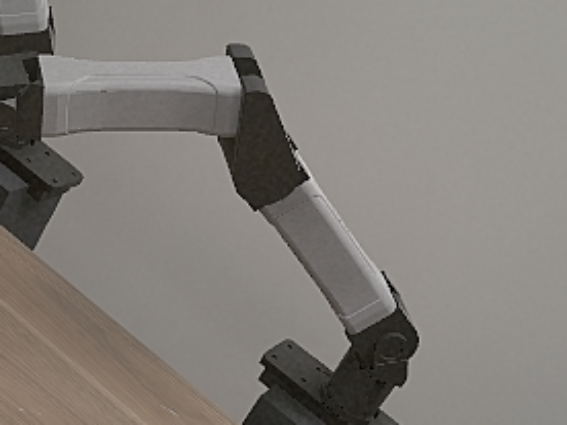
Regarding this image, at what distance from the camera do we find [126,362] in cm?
169.0

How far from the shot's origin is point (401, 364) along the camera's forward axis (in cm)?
173.3

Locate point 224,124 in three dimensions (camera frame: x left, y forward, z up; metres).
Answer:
(0.053, 1.541, 0.080)

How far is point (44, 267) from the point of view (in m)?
1.758

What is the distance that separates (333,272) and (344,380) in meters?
0.153

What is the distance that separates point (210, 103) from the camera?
1.531m

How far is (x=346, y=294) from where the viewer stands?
1.692 meters

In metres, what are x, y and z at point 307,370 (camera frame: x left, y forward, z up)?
(-0.025, 1.823, -0.170)

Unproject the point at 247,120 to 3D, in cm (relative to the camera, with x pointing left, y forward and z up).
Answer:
(3.3, 152.9, 8.3)

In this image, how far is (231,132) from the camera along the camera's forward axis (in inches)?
60.91

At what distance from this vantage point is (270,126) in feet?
5.045

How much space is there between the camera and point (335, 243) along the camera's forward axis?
165.6cm

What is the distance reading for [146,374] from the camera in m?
1.691
